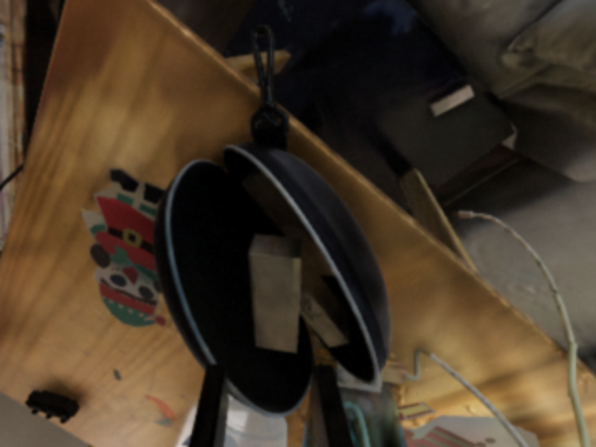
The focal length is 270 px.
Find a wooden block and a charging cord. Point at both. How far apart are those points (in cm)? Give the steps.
Wooden block: pixel (272, 266), depth ~ 12.6 cm
Charging cord: pixel (570, 352), depth ~ 17.2 cm
Gap in the image plane ~ 20.1 cm
Depth gap = 17.2 - 12.6 = 4.6 cm
Total distance = sqrt(gap in the image plane**2 + depth gap**2) = sqrt(20.1**2 + 4.6**2) = 20.6 cm
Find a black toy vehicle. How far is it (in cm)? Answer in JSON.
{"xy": [62, 402], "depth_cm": 36.8}
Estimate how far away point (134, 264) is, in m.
0.224
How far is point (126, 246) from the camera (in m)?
0.216
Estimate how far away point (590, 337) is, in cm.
73.2
